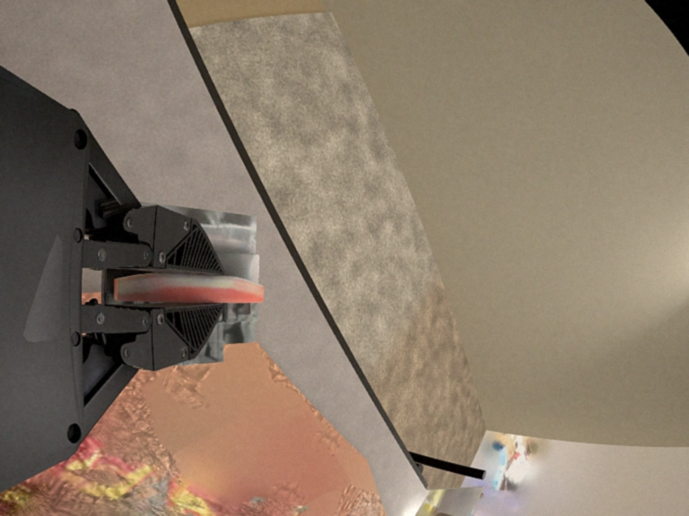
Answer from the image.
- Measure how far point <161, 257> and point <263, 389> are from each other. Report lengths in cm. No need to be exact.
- 32 centimetres
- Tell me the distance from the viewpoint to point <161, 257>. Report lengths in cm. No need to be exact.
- 13 centimetres
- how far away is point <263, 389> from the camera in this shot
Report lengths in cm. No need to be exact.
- 40 centimetres
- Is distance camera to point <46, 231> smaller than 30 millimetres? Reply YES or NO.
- NO
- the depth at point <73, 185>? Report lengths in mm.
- 63 millimetres
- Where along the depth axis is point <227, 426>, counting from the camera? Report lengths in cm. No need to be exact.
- 36 centimetres
